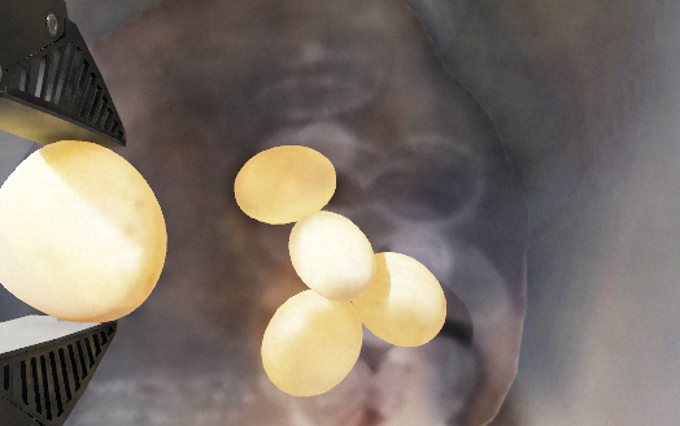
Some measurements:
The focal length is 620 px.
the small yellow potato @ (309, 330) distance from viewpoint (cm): 29.8
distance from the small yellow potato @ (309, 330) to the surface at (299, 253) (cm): 3.7
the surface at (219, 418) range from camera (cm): 33.4
